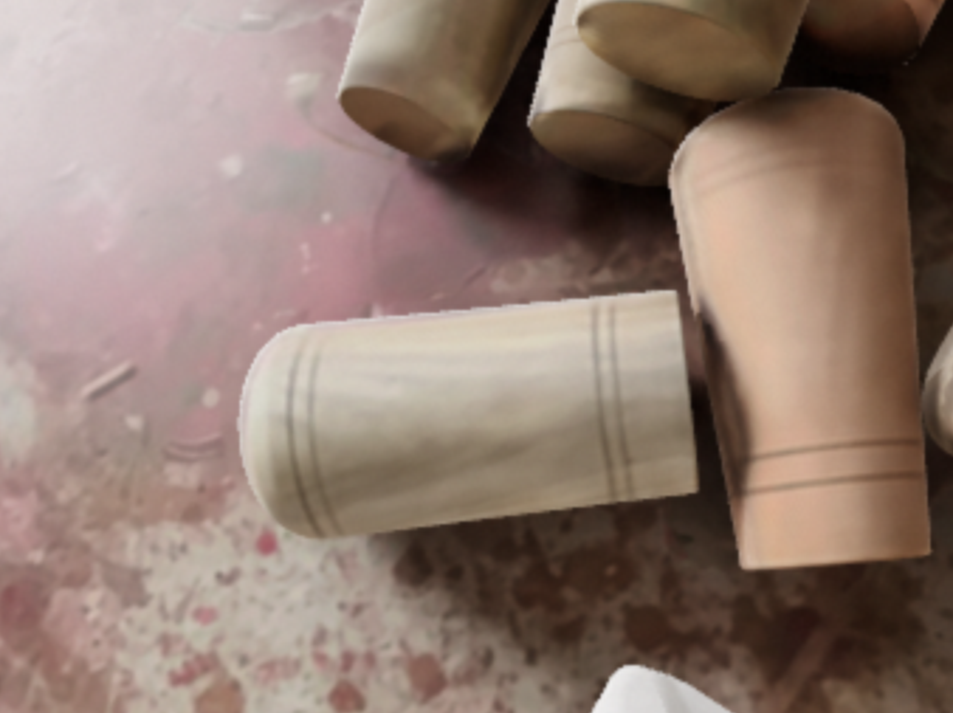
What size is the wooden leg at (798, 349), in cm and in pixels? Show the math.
Physical span ≈ 12.5 cm
Endpoints: (781, 90), (813, 565)
Apparent span = √((813 - 781)² + (565 - 90)²) = 476 px
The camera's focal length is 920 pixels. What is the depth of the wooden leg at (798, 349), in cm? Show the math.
Depth = focal length · physical span / apparent span = 920 · 12.5 / 476 = 24.2 cm
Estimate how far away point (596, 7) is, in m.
0.228
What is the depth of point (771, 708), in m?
0.273
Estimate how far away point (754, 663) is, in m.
0.277
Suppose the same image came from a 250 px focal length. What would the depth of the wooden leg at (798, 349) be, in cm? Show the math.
Depth = focal length · physical span / apparent span = 250 · 12.5 / 476 = 6.6 cm
